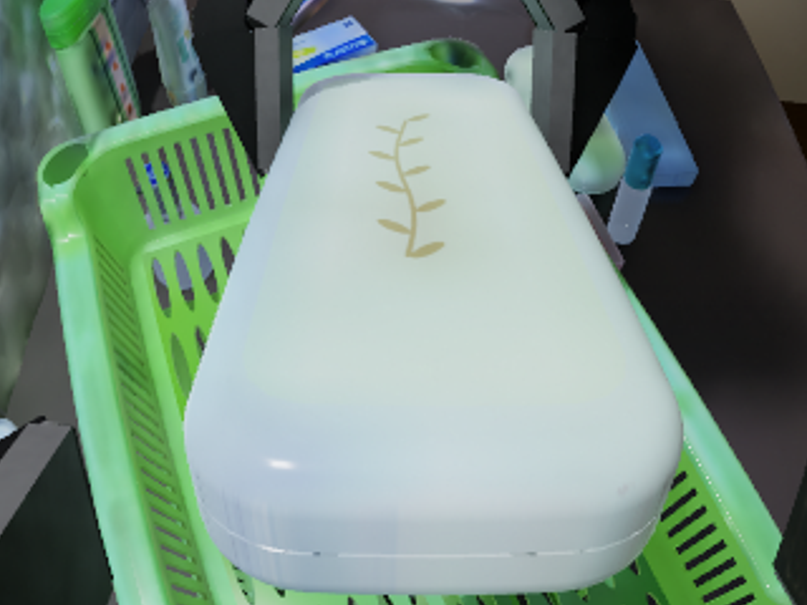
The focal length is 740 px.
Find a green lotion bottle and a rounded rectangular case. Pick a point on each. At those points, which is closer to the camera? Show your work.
Green lotion bottle: pixel (117, 104), depth ≈ 52.9 cm
Rounded rectangular case: pixel (457, 361), depth ≈ 9.3 cm
Compare the depths: 9.3 < 52.9
Closer to the camera: rounded rectangular case
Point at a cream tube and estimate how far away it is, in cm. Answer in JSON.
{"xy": [177, 36], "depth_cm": 54.4}
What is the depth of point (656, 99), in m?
0.58
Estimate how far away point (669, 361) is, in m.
0.24
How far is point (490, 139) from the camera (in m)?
0.16
